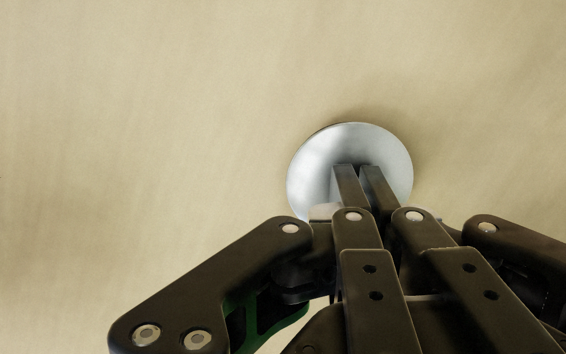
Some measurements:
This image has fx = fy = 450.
Prompt: Tell me the distance from the viewpoint to pixel (x=270, y=350).
[A] 3.2 inches [B] 9.7 inches [C] 4.6 inches [D] 6.7 inches
Response: [B]

Prompt: Tell me the distance from the viewpoint to pixel (x=371, y=294).
[A] 1.6 inches [B] 3.5 inches
Response: [B]

Prompt: Tell me the distance from the viewpoint to pixel (x=299, y=39).
[A] 6.9 inches [B] 14.6 inches
Response: [A]

Prompt: Tell me the distance from the viewpoint to pixel (x=106, y=218).
[A] 3.9 inches [B] 8.2 inches
Response: [B]

Prompt: Tell me the distance from the viewpoint to pixel (x=395, y=56).
[A] 18.9 inches [B] 11.6 inches [C] 4.3 inches [D] 7.1 inches
Response: [D]

Prompt: Tell me the distance from the viewpoint to pixel (x=342, y=139).
[A] 2.6 inches [B] 4.1 inches [C] 6.6 inches
Response: [C]

Prompt: Is pixel (x=152, y=217) at less than 10 inches from the camera?
[A] Yes [B] No
Response: [A]

